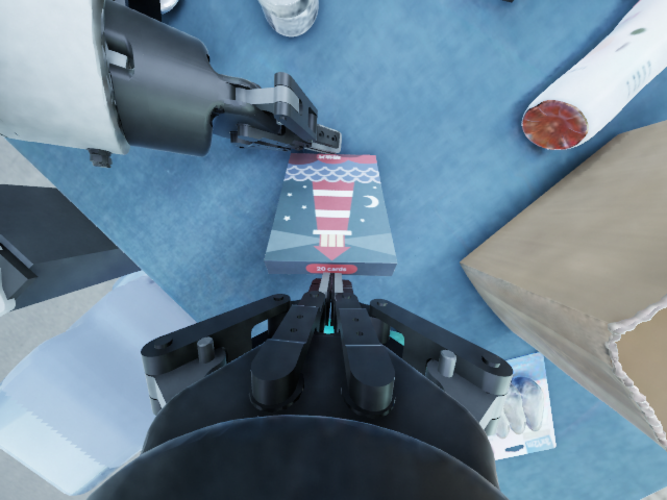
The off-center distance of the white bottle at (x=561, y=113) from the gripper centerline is 20.6 centimetres to the right.
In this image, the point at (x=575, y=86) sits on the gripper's right.
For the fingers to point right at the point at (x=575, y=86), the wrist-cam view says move up.
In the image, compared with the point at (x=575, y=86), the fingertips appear lower.
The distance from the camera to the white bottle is 19.0 centimetres.
